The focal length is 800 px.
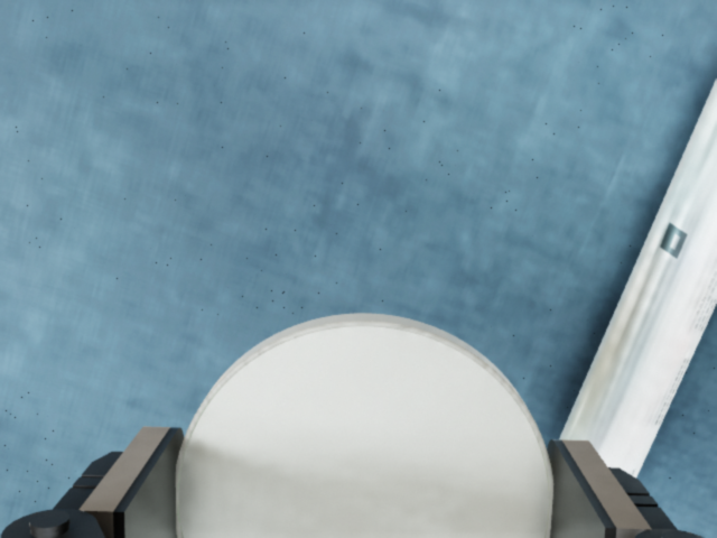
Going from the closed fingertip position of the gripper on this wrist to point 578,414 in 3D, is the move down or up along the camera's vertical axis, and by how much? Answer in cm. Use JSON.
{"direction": "down", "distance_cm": 2.6}

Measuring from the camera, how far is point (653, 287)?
13.56 inches

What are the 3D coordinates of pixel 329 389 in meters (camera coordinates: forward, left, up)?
(0.142, 0.005, -0.021)

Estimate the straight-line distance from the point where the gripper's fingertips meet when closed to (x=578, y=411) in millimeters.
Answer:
238

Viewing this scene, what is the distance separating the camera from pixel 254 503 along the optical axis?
146mm

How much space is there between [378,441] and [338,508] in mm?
15

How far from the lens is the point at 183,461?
14.5 centimetres

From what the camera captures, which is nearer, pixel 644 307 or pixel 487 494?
pixel 487 494

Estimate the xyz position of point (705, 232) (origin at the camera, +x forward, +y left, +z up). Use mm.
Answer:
(334, -145, 15)

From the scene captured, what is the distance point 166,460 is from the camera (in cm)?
13.8

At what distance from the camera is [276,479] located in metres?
0.145

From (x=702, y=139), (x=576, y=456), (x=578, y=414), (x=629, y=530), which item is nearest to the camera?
(x=629, y=530)

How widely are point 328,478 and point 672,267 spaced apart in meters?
0.242

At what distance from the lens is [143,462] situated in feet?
0.429

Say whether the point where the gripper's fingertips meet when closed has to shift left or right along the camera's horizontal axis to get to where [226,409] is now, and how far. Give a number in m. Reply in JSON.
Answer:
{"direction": "left", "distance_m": 0.025}

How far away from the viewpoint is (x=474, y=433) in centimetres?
14.3

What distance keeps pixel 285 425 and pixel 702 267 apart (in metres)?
0.251

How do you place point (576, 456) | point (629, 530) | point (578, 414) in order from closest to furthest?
point (629, 530)
point (576, 456)
point (578, 414)

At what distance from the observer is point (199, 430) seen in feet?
0.473

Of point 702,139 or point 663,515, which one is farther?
point 702,139

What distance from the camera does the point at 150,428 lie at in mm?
146

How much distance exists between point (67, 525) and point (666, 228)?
0.977 ft

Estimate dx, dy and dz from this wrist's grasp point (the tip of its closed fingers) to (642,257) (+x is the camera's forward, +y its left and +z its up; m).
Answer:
(0.202, -0.125, 0.046)

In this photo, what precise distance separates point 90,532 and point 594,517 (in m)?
0.072

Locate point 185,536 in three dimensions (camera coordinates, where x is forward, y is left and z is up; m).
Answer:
(0.148, 0.032, -0.049)
